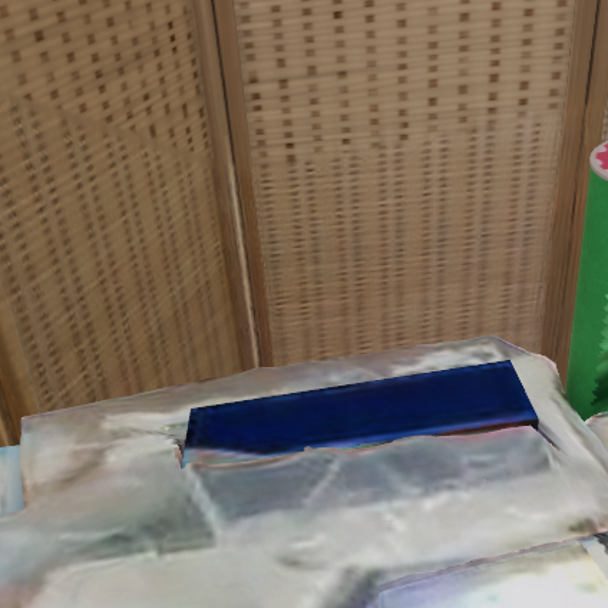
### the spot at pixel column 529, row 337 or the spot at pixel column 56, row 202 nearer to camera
The spot at pixel column 56, row 202, I think.

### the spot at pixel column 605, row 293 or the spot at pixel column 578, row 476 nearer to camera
The spot at pixel column 578, row 476, I think.

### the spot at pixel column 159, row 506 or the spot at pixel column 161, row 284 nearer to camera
The spot at pixel column 159, row 506, I think.

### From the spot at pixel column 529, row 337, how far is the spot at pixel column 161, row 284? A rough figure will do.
I get 60 centimetres.

